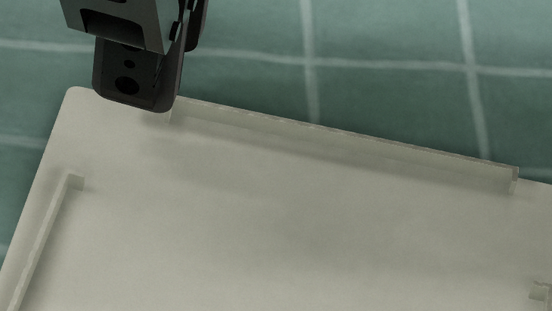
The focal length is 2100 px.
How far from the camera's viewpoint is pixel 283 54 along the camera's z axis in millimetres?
606

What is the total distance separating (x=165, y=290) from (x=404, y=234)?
6.8cm

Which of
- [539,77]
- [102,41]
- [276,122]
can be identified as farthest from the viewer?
[539,77]

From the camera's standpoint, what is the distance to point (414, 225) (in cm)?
56.2

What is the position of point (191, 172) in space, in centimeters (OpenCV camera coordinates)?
(-2.3, 0.4, 56.5)

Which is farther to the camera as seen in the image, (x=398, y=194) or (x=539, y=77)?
(x=539, y=77)

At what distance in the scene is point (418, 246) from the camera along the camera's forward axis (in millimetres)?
558

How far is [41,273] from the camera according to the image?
0.535 meters

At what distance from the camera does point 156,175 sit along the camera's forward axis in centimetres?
56.2

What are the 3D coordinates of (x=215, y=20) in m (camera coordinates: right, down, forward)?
(-0.017, -0.039, 0.612)

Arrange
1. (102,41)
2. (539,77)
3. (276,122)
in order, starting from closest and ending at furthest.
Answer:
(102,41) < (276,122) < (539,77)

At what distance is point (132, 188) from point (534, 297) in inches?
4.32

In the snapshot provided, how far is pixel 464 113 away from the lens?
0.600m

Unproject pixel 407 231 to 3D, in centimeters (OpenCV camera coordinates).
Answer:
(3.5, 2.0, 56.1)

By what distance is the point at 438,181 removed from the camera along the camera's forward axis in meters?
0.574

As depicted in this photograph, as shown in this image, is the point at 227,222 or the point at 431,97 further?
the point at 431,97

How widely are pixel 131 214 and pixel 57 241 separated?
0.022 m

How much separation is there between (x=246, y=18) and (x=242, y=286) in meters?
0.104

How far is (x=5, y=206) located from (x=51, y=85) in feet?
0.156

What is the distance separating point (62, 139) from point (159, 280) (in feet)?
0.176

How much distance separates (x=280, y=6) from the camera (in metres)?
0.620

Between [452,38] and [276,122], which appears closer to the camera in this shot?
[276,122]

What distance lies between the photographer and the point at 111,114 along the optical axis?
0.575 m
